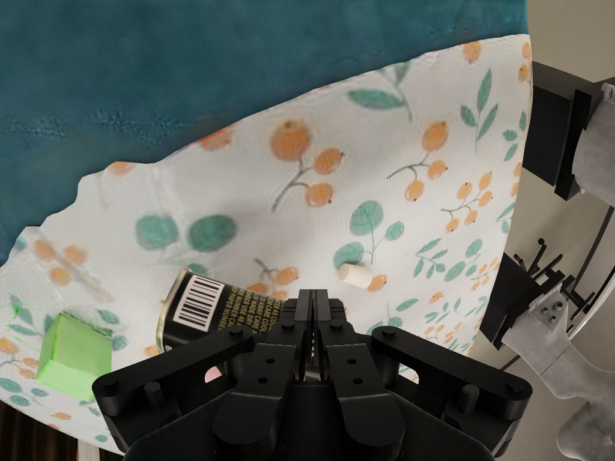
Q: How big is the depth gap between the beige cork near [358, 278] and the green cube near [59, 370]?
A) 4.1 inches
B) 7.3 inches
A: A) 4.1 inches
Q: How big is the depth gap between the spot at [385, 219] and the spot at [130, 198]?
A) 2.0 inches
B) 3.7 inches
C) 6.9 inches
D) 1.1 inches
A: B) 3.7 inches
Q: How big is the depth gap between the spot at [327, 277] and the spot at [409, 419]?
A) 5.0 inches
B) 8.8 inches
A: B) 8.8 inches
Q: How big is the depth gap between the spot at [495, 268] and the spot at [47, 247]?
A) 5.2 inches
B) 10.1 inches
A: B) 10.1 inches
Q: How far off is the spot at [112, 167] from whoever took this picture?
A) 3.3 inches
B) 1.7 inches
C) 6.4 inches
A: C) 6.4 inches
Q: The beige cork near [358, 278] is how far from the green cube near [59, 370]?
A) 10.4 inches
B) 15.5 inches
C) 23.1 inches
D) 7.0 inches
A: A) 10.4 inches
Q: Distance, the spot at [130, 198] to the spot at [495, 268]?
A) 18.7 inches
B) 32.9 inches
A: A) 18.7 inches
